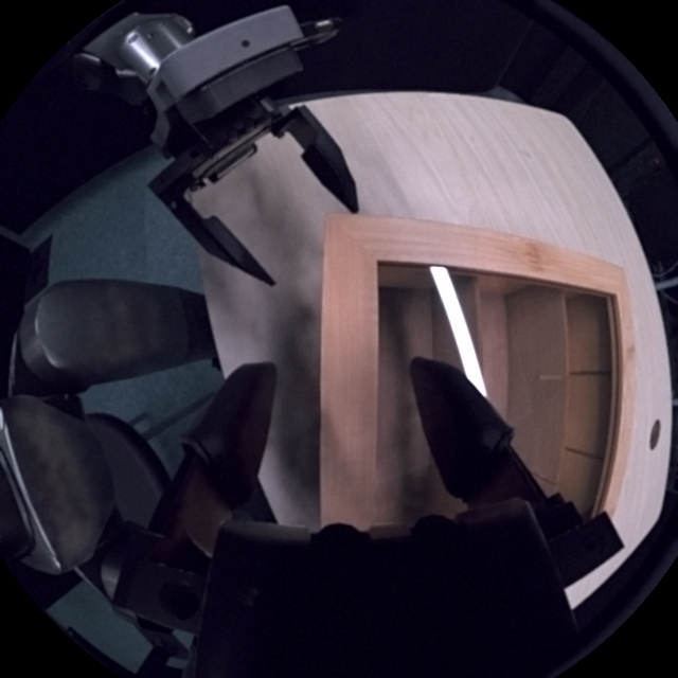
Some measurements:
distance camera to the spot at pixel (424, 207) (mm): 215
far object the spot at pixel (483, 77) vs the spot at pixel (176, 129): spot at pixel (483, 77)
the spot at pixel (528, 144) camera range (mm): 235
the spot at pixel (528, 144) → the spot at pixel (510, 598) length (mm): 419
the spot at pixel (510, 598) camera depth (mm): 14
